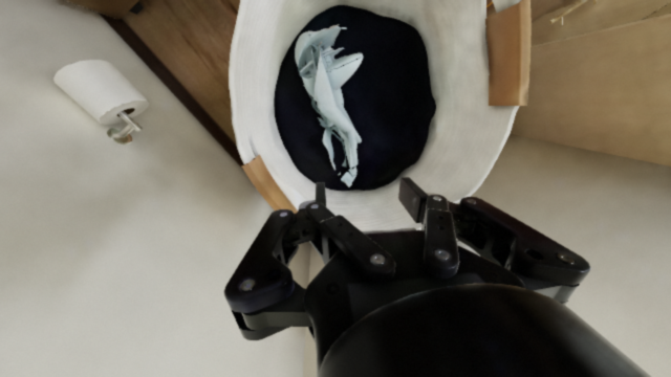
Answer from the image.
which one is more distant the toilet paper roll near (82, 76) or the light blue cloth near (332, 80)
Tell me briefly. The toilet paper roll is more distant.
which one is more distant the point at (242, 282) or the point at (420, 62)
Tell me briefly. The point at (420, 62) is more distant.
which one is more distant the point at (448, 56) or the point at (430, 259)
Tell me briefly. The point at (448, 56) is more distant.
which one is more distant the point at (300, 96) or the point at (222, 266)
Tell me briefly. The point at (222, 266) is more distant.
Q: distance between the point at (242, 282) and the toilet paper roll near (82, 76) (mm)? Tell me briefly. About 707 mm, straight-line.
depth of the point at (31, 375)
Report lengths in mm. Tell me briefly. Around 266 mm.
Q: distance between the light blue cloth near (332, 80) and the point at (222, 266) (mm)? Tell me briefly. My estimate is 607 mm.
